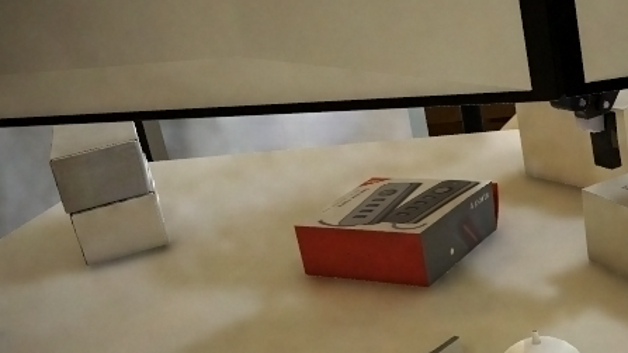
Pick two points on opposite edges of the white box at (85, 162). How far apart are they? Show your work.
True span: about 7.8 cm
Edges: (51, 172), (141, 148)
Span in pixels = sqrt((141 - 51)^2 + (172 - 148)^2) = 93 px
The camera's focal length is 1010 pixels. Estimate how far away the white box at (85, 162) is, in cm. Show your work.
Depth = focal length * true span / span in pixels = 1010 * 7.8 / 93 = 84.7 cm
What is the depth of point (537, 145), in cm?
92.4
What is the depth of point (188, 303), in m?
0.80
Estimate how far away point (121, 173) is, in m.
0.90
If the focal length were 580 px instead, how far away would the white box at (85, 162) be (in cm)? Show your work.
Depth = focal length * true span / span in pixels = 580 * 7.8 / 93 = 48.6 cm
